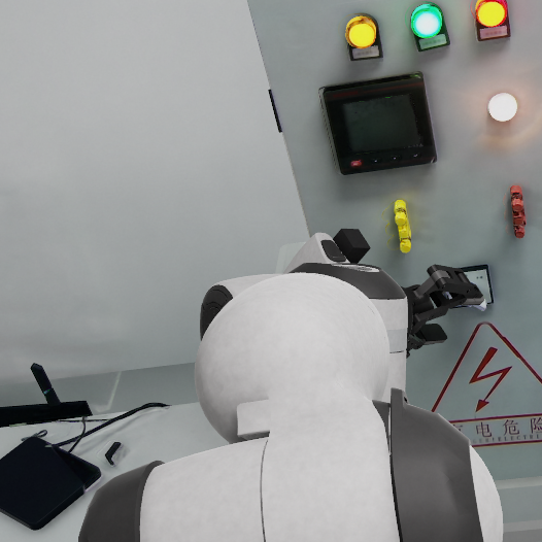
Compute the depth of the spot at (322,39) in camera coordinates. (in inches) Answer: 43.5
How far is the black box @ (26,499) from where the picture was taken (inches)? Answer: 66.1
Estimate how far from the lens the spot at (224,414) is. (in inches) Answer: 24.2
